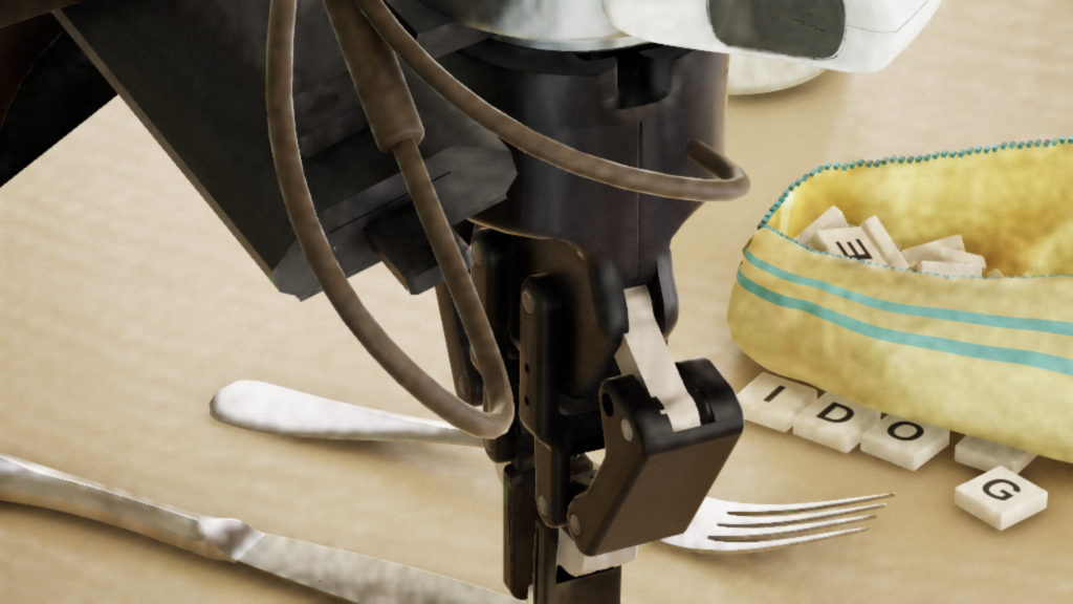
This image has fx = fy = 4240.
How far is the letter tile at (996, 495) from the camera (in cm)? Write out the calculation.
Real size ~ 2.0 cm
Endpoints: (969, 480), (1031, 515)
Size in pixels = sqrt((1031 - 969)**2 + (515 - 480)**2) = 71 px
Distance = focal length * real size / size in pixels = 4240 * 2.0 / 71 = 119.4 cm
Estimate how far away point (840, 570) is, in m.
1.168
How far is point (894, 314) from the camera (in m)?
1.213
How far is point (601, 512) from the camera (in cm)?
100.5
